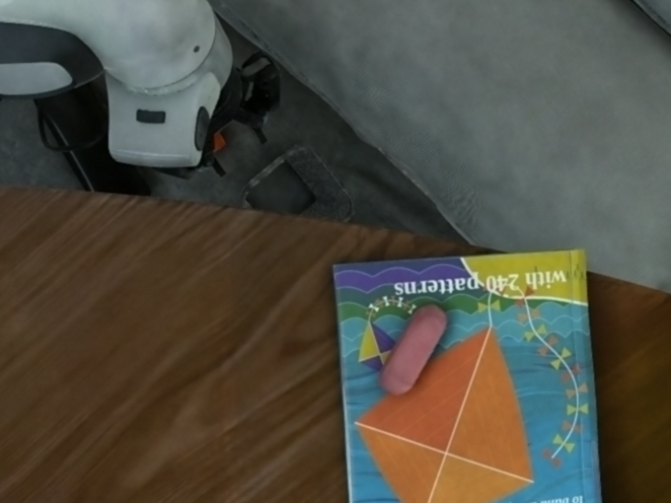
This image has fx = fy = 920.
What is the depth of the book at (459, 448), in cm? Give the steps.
Real span ≈ 16.2 cm
Edge pixels: (345, 456), (597, 439)
Span in pixels = √((597 − 345)² + (456 − 439)²) = 253 px
Depth = focal length × real span / span in pixels = 920 × 16.2 / 253 = 58.9 cm
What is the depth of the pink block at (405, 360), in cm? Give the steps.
Real span ≈ 5.9 cm
Edge pixels: (388, 391), (437, 306)
Span in pixels = √((437 − 388)² + (391 − 306)²) = 98 px
Depth = focal length × real span / span in pixels = 920 × 5.9 / 98 = 55.4 cm
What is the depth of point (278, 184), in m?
1.085
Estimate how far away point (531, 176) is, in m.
0.938
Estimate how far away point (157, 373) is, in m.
0.559
